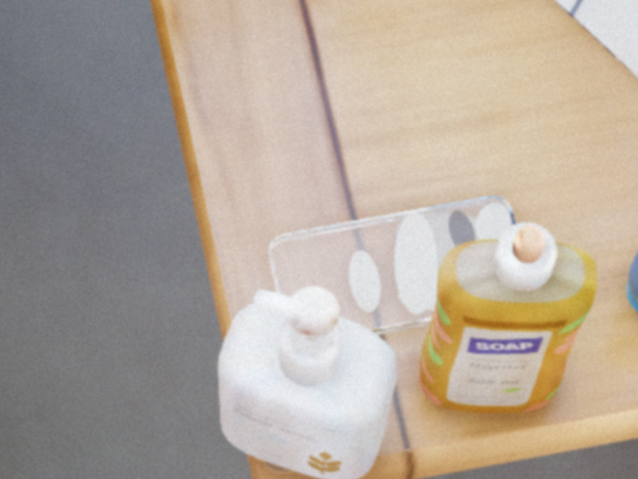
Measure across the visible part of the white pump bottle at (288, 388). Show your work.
True size ≈ 9.2 cm
Opposite edges: (218, 372), (389, 411)
Apparent size = √((389 - 218)² + (411 - 372)²) = 175 px
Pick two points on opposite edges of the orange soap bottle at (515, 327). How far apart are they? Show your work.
True size ≈ 7.9 cm
Opposite edges: (433, 310), (574, 340)
Apparent size = √((574 - 433)² + (340 - 310)²) = 144 px
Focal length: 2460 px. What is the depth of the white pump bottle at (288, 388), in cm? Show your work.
Distance from the camera = focal length × true size / apparent size = 2460 × 9.2 / 175 = 129.3 cm
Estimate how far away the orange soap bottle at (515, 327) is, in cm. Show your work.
Distance from the camera = focal length × true size / apparent size = 2460 × 7.9 / 144 = 135.0 cm
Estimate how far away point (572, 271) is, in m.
1.272
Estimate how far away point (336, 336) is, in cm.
126.5
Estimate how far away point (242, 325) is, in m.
1.300
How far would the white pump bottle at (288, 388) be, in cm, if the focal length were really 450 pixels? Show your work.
Distance from the camera = focal length × true size / apparent size = 450 × 9.2 / 175 = 23.7 cm
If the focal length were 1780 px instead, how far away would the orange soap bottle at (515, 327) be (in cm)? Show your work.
Distance from the camera = focal length × true size / apparent size = 1780 × 7.9 / 144 = 97.7 cm
